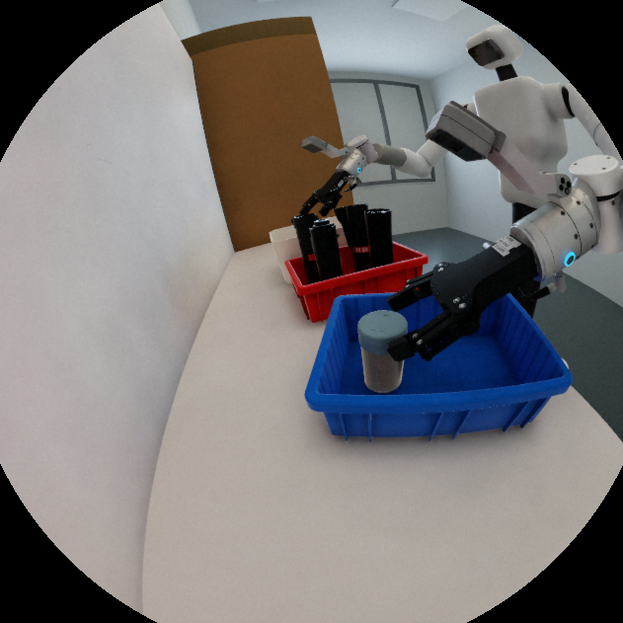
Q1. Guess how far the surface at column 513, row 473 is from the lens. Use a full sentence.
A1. The surface at column 513, row 473 appears at a camera distance of 12.1 centimetres.

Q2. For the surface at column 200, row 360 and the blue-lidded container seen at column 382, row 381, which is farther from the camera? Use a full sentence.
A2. In terms of distance to the camera, between the surface at column 200, row 360 and the blue-lidded container seen at column 382, row 381 the larger belongs to the surface at column 200, row 360.

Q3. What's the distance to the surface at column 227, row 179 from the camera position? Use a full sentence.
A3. The surface at column 227, row 179 appears at a camera distance of 92.5 centimetres.

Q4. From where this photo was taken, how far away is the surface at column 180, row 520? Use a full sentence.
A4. Relative to the camera, the surface at column 180, row 520 sits at a depth of 14.0 centimetres.

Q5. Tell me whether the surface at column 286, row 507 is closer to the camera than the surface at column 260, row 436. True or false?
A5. true

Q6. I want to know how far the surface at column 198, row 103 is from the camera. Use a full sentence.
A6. As far as I can tell, the surface at column 198, row 103 is 70.1 centimetres from the camera.

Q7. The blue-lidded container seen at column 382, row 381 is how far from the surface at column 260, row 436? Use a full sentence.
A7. The direct distance between the surface at column 260, row 436 and the blue-lidded container seen at column 382, row 381 works out to 14.3 centimetres.

